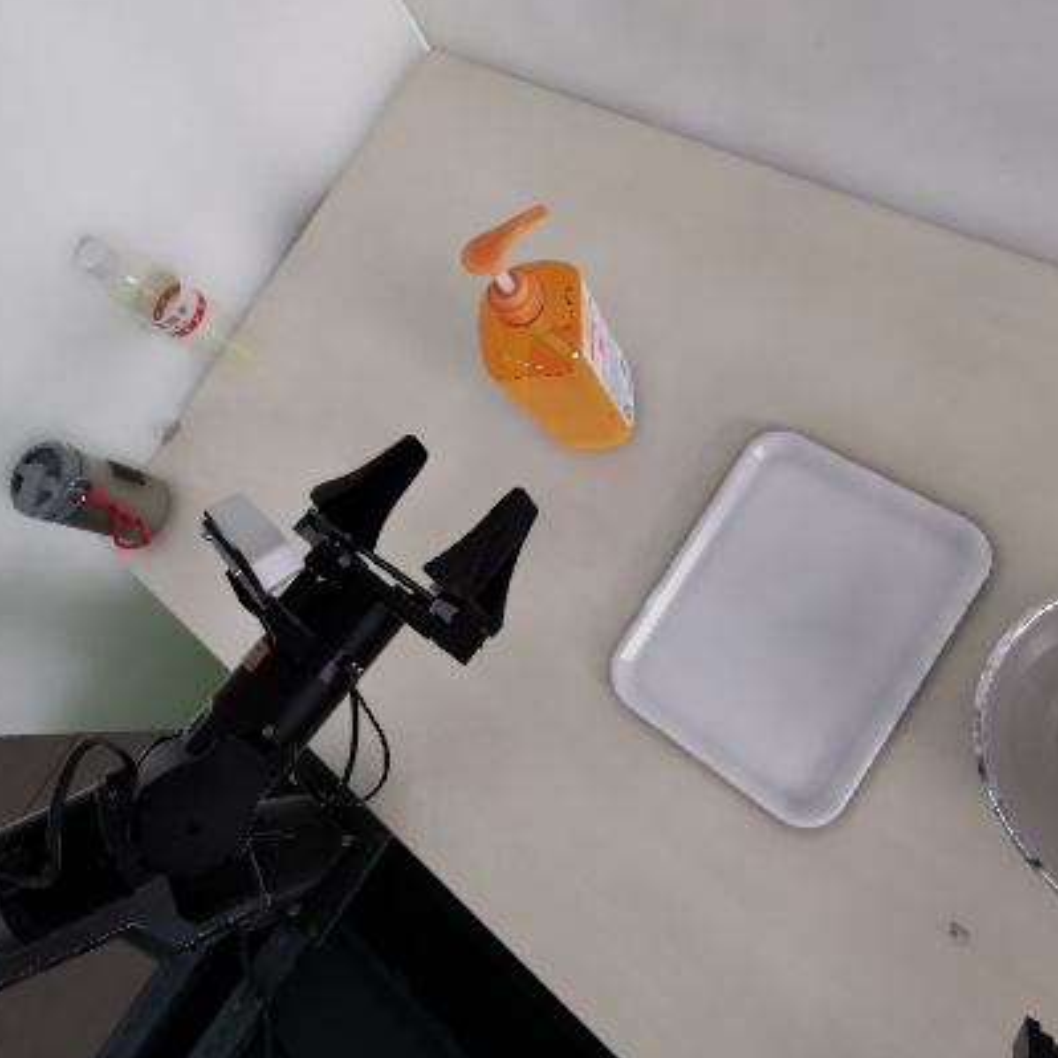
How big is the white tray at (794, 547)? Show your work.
True span ~ 26.0 cm
Edge pixels: (708, 763), (885, 479)
Span in pixels = sqrt((885 - 708)**2 + (763 - 479)**2) = 335 px
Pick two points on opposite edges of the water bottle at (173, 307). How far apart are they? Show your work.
True span ~ 21.4 cm
Edge pixels: (82, 247), (252, 360)
Span in pixels = sqrt((252 - 82)**2 + (360 - 247)**2) = 204 px
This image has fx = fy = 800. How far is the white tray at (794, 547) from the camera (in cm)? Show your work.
Distance = focal length * true span / span in pixels = 800 * 26.0 / 335 = 62.1 cm
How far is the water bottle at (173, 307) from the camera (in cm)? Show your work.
Distance = focal length * true span / span in pixels = 800 * 21.4 / 204 = 83.9 cm
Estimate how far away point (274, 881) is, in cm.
58.6
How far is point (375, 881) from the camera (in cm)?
71.4
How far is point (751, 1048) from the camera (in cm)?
56.1
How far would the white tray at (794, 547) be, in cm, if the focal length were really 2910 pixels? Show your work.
Distance = focal length * true span / span in pixels = 2910 * 26.0 / 335 = 225.9 cm
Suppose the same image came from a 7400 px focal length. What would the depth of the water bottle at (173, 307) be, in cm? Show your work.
Distance = focal length * true span / span in pixels = 7400 * 21.4 / 204 = 776.3 cm
